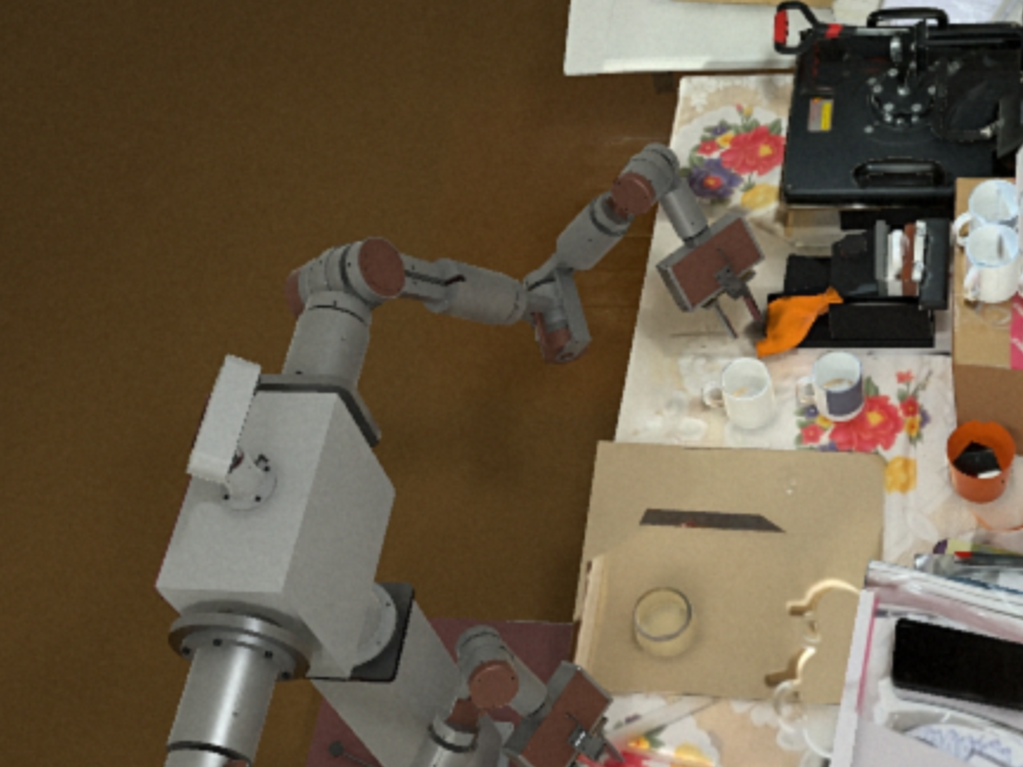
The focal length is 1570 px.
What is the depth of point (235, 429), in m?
1.80
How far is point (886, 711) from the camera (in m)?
2.00
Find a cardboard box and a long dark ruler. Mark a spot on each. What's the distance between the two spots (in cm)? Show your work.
Cardboard box: at (988, 368), depth: about 227.8 cm
Long dark ruler: at (730, 519), depth: about 247.0 cm
Offset across the image: about 44.4 cm
Depth offset = 247.0 - 227.8 = 19.2 cm
Distance = sqrt(offset across the image^2 + depth offset^2) = sqrt(44.4^2 + 19.2^2) = 48.4 cm
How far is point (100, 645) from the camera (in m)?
3.39
